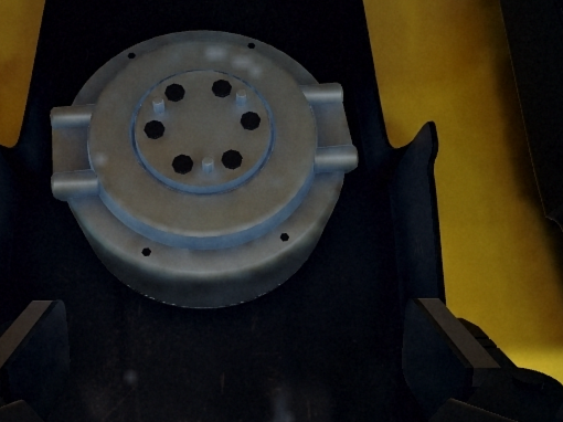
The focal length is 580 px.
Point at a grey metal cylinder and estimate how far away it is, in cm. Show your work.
Pixel: (141, 154)
Endpoints: (75, 98), (322, 233)
Span in the image = √((322 - 75)² + (233 - 98)²) = 281 px
Physical span ≈ 9.3 cm
Depth = focal length × physical span / span in the image = 580 × 9.3 / 281 = 19.2 cm
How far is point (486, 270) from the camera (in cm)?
22.3
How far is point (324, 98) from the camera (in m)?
0.190
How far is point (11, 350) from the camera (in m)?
0.115
